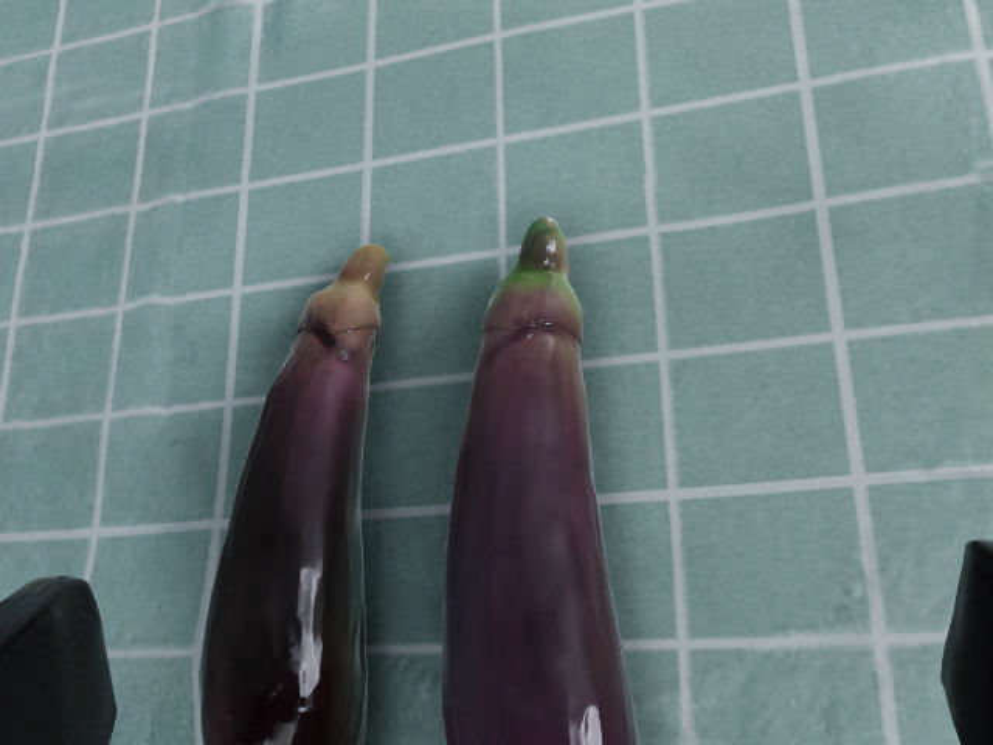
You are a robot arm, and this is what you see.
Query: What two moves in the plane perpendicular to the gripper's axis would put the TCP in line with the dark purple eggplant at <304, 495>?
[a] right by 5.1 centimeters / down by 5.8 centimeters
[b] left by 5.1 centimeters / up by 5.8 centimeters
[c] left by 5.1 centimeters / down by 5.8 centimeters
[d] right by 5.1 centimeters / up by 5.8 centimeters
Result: c
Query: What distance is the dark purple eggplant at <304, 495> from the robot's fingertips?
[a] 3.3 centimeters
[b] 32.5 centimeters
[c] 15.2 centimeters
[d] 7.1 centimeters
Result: c
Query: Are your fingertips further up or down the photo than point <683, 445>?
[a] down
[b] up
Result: a
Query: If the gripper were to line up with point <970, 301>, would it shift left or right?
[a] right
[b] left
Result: a
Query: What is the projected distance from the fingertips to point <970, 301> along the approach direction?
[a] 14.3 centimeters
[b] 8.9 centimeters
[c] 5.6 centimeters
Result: a
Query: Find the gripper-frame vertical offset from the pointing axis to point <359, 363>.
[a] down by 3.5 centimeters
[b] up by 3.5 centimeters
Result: a
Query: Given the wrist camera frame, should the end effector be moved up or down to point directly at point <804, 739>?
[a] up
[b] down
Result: b
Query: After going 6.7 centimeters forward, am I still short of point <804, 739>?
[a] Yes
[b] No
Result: a
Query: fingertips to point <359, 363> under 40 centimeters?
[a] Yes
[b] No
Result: a
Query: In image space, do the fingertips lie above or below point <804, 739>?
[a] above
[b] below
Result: a
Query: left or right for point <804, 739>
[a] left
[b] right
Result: b
